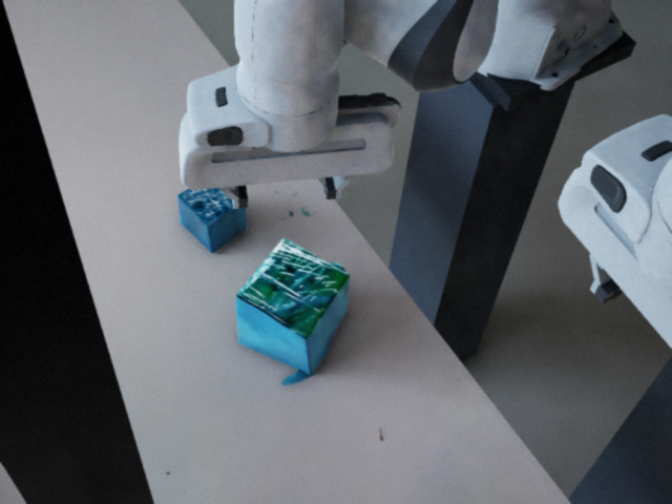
Of the spot at pixel (392, 91) and the spot at pixel (634, 387), the one with the larger depth is the spot at pixel (392, 91).
The spot at pixel (634, 387) lies at a distance from the spot at pixel (6, 458) of about 5 ft.
The camera depth at the spot at pixel (542, 312) is 6 ft.
